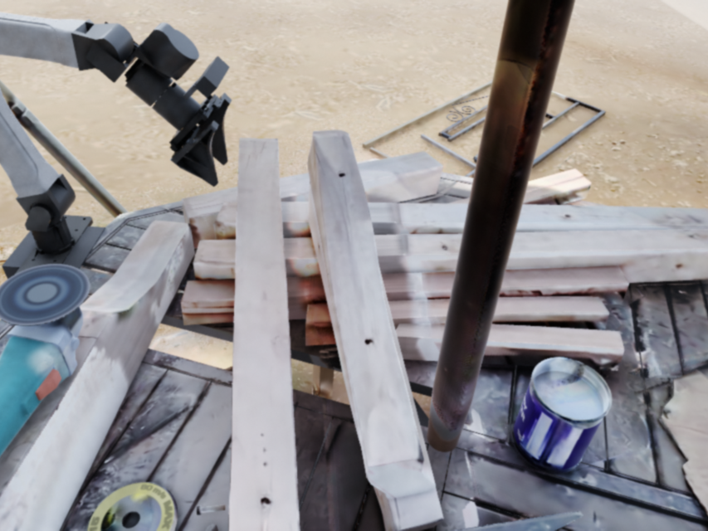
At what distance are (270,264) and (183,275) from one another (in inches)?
10.88

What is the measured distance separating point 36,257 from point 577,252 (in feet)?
3.42

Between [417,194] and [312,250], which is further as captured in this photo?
[417,194]

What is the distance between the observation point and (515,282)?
1.03 meters

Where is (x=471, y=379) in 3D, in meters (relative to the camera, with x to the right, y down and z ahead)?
(0.148, 0.144, 0.710)

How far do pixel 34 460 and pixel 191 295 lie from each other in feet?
1.22

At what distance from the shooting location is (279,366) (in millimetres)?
768

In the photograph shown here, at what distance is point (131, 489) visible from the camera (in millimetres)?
763

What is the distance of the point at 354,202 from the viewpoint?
909mm

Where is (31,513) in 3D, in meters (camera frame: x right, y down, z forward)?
(-0.367, 0.284, 0.663)

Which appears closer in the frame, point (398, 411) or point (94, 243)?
point (398, 411)

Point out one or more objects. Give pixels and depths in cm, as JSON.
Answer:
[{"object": "pale pink wooden plank", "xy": [586, 284], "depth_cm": 103.6}, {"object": "light wooden beam", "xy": [256, 482], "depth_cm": 65.7}, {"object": "pale wooden beam", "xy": [671, 219], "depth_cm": 115.9}, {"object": "knotted wooden beam", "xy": [641, 255], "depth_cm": 108.7}]

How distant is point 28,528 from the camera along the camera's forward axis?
659mm

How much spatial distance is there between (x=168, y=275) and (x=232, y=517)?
499 mm

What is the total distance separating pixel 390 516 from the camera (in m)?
0.70

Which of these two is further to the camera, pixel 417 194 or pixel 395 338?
pixel 417 194

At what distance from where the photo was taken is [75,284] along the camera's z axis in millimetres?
695

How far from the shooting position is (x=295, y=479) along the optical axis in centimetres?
66.4
